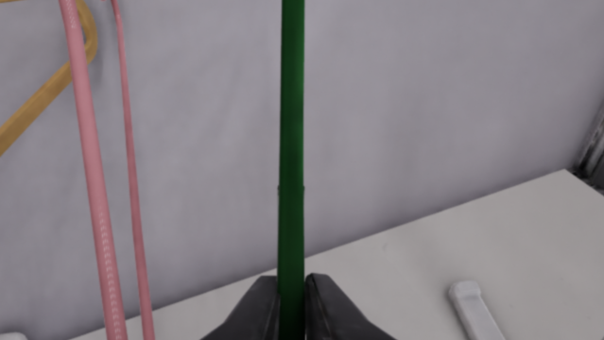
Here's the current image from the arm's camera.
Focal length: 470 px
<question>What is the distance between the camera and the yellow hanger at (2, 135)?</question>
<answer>258 mm.</answer>
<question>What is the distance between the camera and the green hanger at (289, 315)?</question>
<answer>94 mm.</answer>
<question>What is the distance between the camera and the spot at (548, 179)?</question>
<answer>762 mm.</answer>
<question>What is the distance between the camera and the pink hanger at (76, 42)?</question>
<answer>127 mm.</answer>
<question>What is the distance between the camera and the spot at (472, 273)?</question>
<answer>613 mm.</answer>
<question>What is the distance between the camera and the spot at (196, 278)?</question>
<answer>594 mm.</answer>
